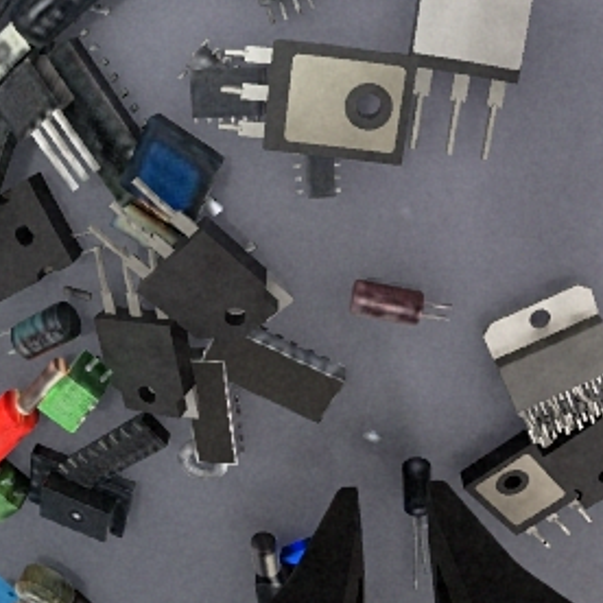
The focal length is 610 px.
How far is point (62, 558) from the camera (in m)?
0.128
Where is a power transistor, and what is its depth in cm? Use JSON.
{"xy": [466, 49], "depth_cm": 8.0}
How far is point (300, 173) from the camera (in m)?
0.093
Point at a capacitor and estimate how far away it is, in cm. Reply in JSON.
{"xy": [416, 490], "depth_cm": 11.1}
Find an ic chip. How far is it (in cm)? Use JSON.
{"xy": [285, 372], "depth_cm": 10.1}
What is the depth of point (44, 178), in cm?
9.1
